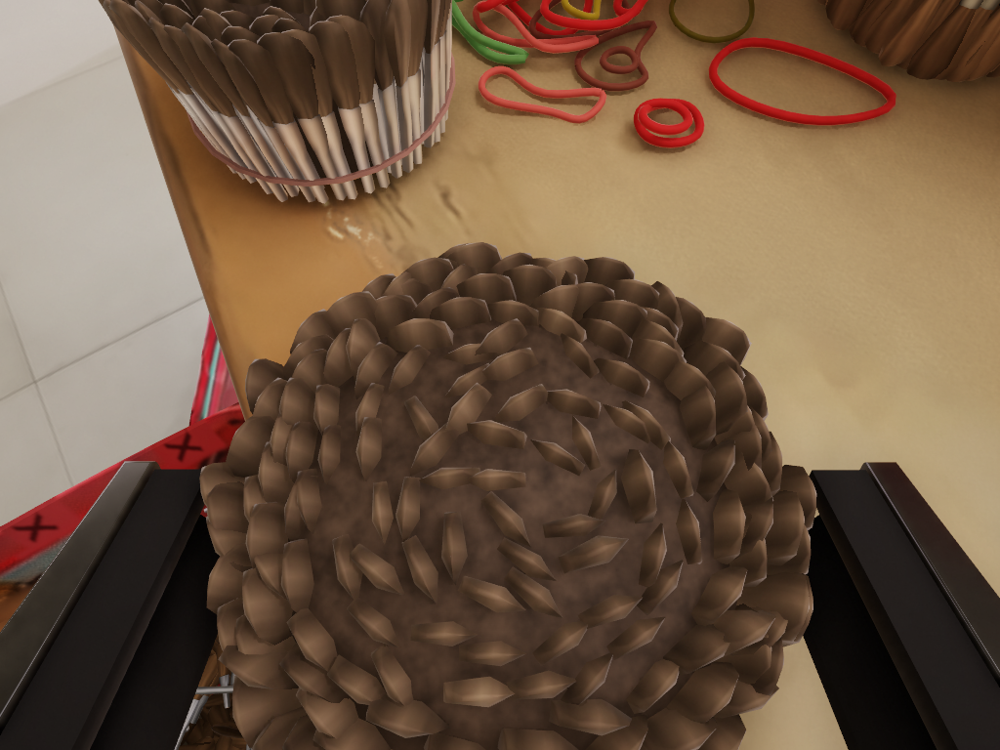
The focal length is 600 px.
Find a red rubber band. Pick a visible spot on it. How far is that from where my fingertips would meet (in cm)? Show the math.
Where the fingertips would meet: at (508, 443), depth ~ 10.0 cm
Red rubber band: at (871, 78), depth ~ 16.1 cm
Forward = object depth - fingertip depth = 16.1 - 10.0 = 6.1 cm
Right of the fingertips ~ 9.9 cm
Down from the fingertips ~ -9.1 cm
Distance = sqrt(forward**2 + right**2 + down**2) = sqrt(6.1**2 + 9.9**2 + (-9.1)**2) = 14.8 cm
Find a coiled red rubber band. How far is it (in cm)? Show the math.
Pixel: (680, 105)
Opposite edges: (633, 121), (704, 125)
Size in pixels = sqrt((704 - 633)**2 + (125 - 121)**2) = 71 px
Real size ~ 1.8 cm
Depth = focal length * real size / size in pixels = 600 * 1.8 / 71 = 15.2 cm
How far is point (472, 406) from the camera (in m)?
0.075
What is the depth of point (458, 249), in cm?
8.5
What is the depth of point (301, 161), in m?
0.131
